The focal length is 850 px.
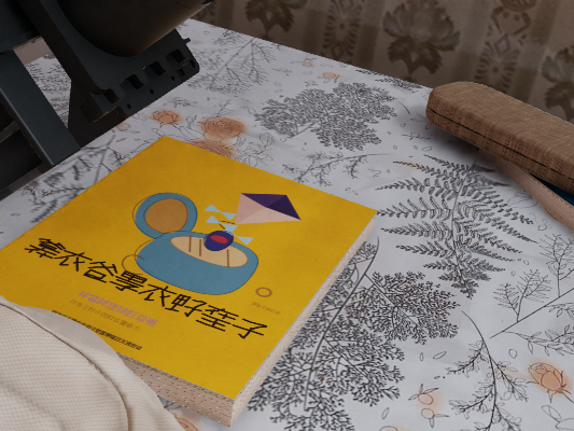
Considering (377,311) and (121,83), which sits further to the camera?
(377,311)

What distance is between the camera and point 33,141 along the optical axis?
1.180ft

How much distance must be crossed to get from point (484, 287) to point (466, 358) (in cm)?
6.4

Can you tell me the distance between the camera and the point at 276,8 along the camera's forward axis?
2.537ft

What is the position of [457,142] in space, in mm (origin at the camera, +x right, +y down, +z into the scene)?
(123, -52, 615)

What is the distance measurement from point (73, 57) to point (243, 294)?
134 mm

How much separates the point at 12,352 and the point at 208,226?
0.597ft

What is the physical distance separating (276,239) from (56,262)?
4.49 inches

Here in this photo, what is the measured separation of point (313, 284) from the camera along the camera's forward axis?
1.382 ft

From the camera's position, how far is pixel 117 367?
28.7 cm

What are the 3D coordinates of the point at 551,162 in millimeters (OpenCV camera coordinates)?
(168, -34, 541)

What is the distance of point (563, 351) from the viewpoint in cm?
42.8

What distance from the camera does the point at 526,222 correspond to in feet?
1.75

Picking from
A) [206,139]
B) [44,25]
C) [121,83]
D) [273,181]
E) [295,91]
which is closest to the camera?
[44,25]

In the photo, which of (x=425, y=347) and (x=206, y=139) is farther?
(x=206, y=139)

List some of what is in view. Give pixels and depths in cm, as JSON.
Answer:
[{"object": "yellow book", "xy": [140, 242], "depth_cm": 43.1}, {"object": "brown elongated case", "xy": [474, 116], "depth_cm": 57.7}]

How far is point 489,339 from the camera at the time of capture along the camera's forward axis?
1.403 ft

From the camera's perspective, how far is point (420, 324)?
429 mm
